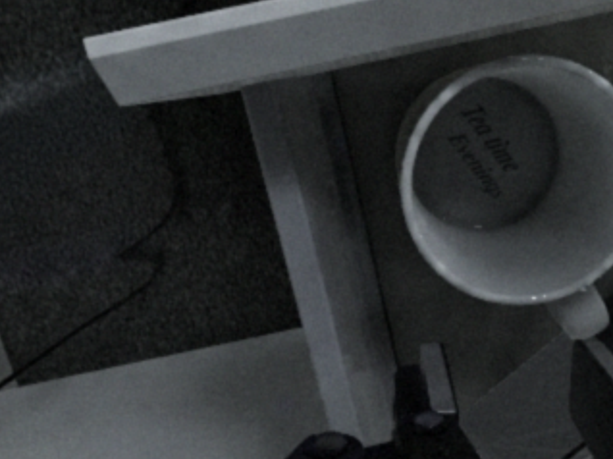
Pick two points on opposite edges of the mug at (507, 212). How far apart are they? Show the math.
True span ≈ 8.8 cm
Endpoints: (480, 298), (558, 58)
Span in pixels = sqrt((558 - 480)^2 + (298 - 58)^2) = 252 px
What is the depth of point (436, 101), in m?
0.218
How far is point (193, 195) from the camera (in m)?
1.018
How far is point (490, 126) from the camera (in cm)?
31.3
